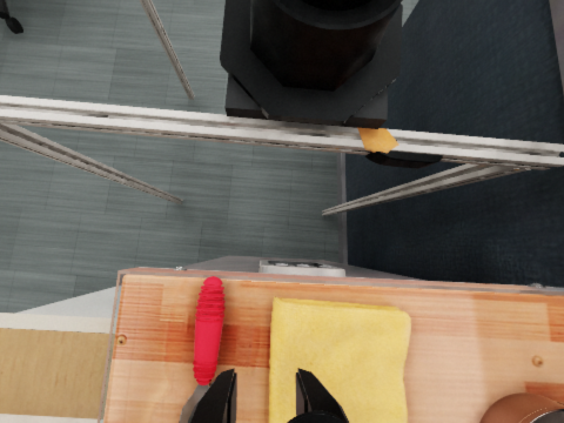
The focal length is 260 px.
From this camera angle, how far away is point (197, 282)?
22.1cm

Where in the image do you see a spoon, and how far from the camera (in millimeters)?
(202, 353), 197 millimeters

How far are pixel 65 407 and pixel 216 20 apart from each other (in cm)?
135.3

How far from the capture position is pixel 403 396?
0.211 m

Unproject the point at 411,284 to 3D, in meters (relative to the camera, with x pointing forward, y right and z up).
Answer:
(0.233, 0.110, -0.064)

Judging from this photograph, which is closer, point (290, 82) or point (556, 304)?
point (290, 82)

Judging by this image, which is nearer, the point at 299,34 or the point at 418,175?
the point at 299,34

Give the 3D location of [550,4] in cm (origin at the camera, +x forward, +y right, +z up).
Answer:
(28.9, 27.3, 21.3)

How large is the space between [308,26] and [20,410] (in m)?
0.679

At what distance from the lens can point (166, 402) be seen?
0.206 metres

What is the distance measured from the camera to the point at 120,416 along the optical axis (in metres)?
0.201

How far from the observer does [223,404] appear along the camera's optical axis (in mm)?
107

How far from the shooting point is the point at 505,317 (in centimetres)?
24.0

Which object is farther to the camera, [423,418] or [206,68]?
[206,68]

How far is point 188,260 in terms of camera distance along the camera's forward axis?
940mm

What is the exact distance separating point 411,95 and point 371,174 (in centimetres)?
23.2

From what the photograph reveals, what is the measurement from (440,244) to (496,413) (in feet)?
0.928

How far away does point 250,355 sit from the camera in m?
0.217
